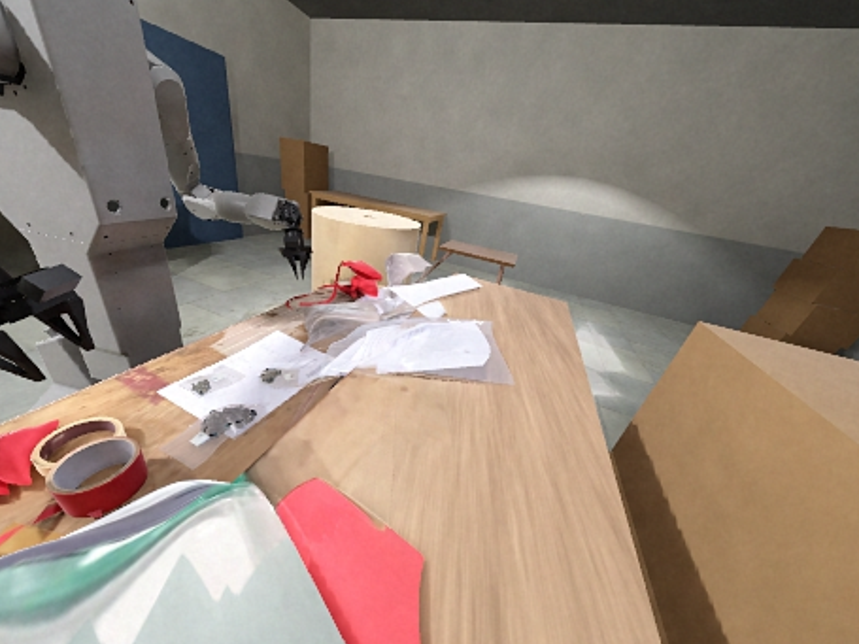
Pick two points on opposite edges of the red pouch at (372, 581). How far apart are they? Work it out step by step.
Real size: about 8.5 cm
Endpoints: (325, 606), (422, 555)
Size in the image = sqrt((422 - 325)^2 + (606 - 555)^2) = 110 px
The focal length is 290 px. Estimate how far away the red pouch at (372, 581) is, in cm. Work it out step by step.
Distance = focal length * real size / size in the image = 290 * 8.5 / 110 = 22.4 cm
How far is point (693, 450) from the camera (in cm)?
47.1
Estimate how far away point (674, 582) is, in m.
0.428
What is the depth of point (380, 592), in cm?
23.0
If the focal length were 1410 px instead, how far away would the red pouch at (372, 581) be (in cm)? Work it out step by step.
Distance = focal length * real size / size in the image = 1410 * 8.5 / 110 = 109.0 cm
